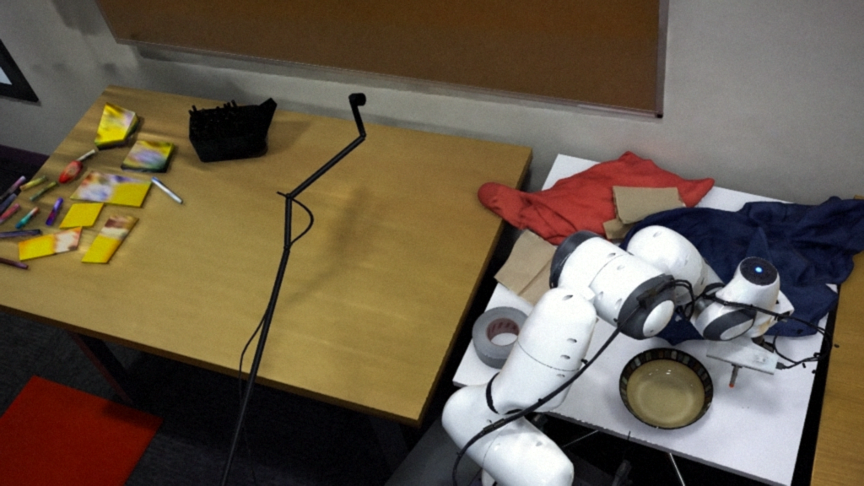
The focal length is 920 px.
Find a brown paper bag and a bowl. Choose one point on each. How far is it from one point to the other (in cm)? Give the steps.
Brown paper bag: pixel (636, 207), depth ≈ 231.0 cm
Bowl: pixel (670, 392), depth ≈ 204.8 cm
Difference across the image ≈ 42.2 cm
Depth difference = 231.0 - 204.8 = 26.2 cm
Distance = sqrt(difference across the image^2 + depth difference^2) = sqrt(42.2^2 + 26.2^2) = 49.7 cm
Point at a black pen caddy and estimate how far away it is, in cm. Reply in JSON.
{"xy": [254, 116], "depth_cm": 262.4}
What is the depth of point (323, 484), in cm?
280.9
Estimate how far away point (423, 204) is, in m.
2.480
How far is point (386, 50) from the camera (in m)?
2.526
